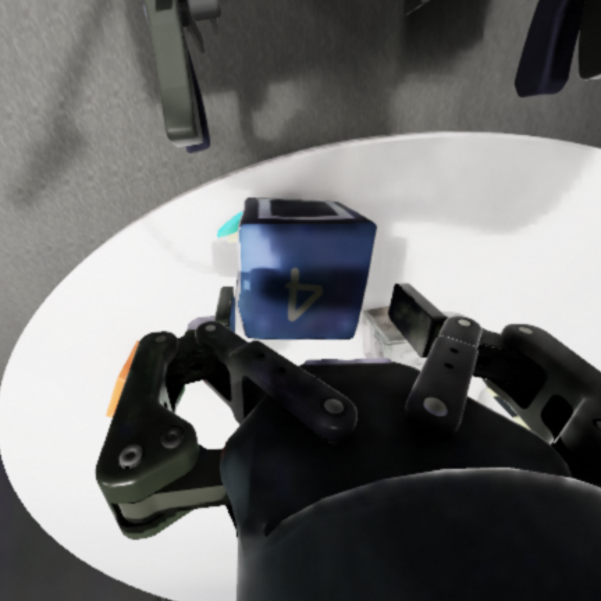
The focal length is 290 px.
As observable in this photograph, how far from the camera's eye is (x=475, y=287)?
0.301m

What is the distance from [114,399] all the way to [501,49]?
116.8 centimetres

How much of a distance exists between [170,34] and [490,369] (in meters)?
0.215

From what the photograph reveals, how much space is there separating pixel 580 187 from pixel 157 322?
363 millimetres

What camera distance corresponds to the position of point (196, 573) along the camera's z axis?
53.4 cm

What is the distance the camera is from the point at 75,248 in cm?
86.8

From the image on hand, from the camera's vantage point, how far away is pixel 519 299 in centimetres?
31.7

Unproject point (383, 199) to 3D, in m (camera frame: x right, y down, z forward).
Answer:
(0.055, -0.079, 0.245)

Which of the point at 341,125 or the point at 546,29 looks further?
the point at 341,125

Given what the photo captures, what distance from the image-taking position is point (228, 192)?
0.715 feet

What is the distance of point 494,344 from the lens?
0.127 m

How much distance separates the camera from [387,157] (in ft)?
0.756

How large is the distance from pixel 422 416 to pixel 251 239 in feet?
0.388

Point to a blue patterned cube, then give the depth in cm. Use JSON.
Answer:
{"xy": [315, 288], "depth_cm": 17.9}

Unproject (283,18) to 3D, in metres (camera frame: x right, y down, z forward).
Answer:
(-0.068, -0.699, 0.725)

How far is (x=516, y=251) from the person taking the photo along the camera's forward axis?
29.0 centimetres

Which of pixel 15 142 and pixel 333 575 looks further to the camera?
pixel 15 142

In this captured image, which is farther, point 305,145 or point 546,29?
point 305,145
